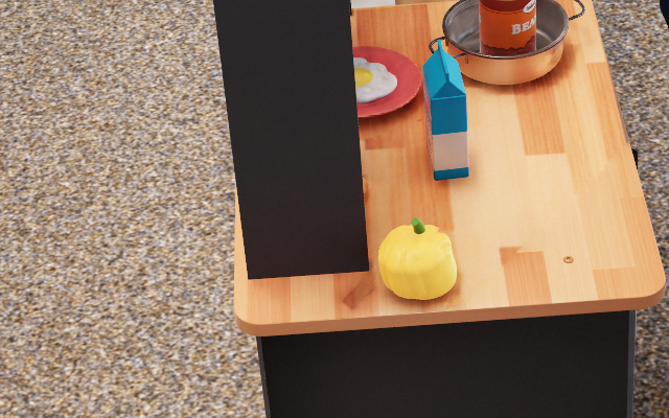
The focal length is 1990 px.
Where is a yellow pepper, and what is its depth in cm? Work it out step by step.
Location: (410, 270)
Edge pixels: (407, 225), (426, 299)
Apparent size = √((426 - 407)² + (299 - 225)²) = 76 px
True size ≈ 5.1 cm
Depth = focal length × true size / apparent size = 1990 × 5.1 / 76 = 133.5 cm
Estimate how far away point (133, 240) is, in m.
2.265
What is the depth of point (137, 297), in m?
2.186
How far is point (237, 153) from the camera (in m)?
1.305
